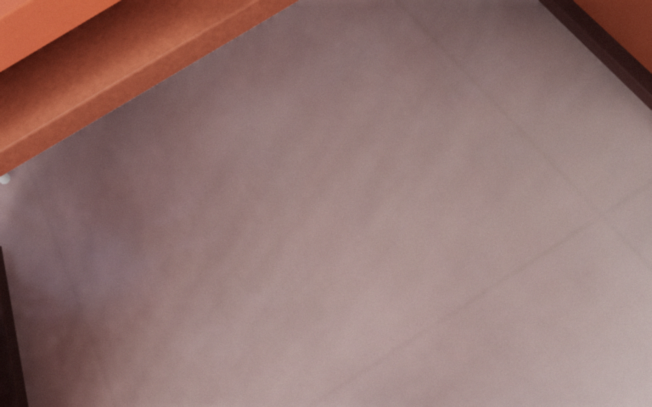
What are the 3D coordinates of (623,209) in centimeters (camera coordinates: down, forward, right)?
(0.8, 100.8, 44.4)

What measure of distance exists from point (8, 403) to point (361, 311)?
1.954ft

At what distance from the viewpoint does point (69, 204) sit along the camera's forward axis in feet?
4.262

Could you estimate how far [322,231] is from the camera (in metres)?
1.127

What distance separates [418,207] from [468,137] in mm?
150

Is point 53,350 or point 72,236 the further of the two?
point 72,236

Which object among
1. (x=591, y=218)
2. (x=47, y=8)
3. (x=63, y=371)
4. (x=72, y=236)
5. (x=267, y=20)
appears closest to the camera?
(x=47, y=8)

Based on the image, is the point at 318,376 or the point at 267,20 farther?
the point at 267,20

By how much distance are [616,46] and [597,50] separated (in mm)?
31

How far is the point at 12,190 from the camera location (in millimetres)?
1356

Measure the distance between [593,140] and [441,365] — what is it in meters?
0.432

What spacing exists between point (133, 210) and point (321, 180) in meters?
0.361

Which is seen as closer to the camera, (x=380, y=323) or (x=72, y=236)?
(x=380, y=323)

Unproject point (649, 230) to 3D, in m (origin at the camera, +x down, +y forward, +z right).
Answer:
(0.039, 0.984, 0.470)

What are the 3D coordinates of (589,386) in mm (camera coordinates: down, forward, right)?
(247, 912, 356)

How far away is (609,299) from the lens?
3.133ft

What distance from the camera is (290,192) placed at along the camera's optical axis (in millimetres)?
1177

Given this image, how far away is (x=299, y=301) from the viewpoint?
1.081 meters

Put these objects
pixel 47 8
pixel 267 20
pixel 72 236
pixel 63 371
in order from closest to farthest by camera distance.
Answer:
pixel 47 8
pixel 63 371
pixel 72 236
pixel 267 20

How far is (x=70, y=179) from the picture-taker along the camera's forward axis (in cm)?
132.8

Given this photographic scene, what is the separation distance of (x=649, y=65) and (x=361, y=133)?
1.551 feet

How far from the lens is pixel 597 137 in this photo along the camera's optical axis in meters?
1.070

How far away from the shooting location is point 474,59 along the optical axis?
3.935ft
